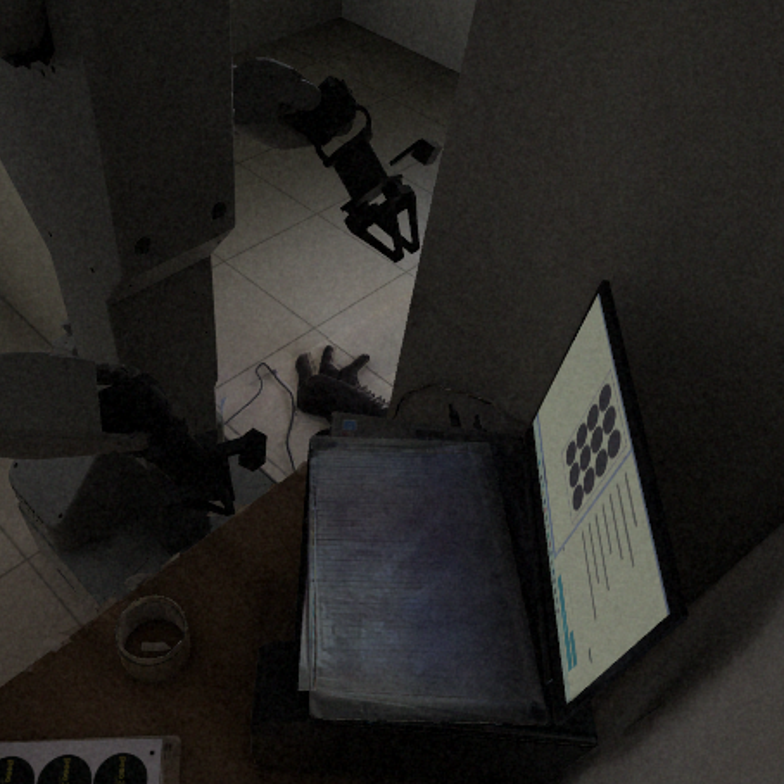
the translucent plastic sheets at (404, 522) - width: 22.5 centimeters
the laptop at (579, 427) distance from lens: 68.8 centimeters
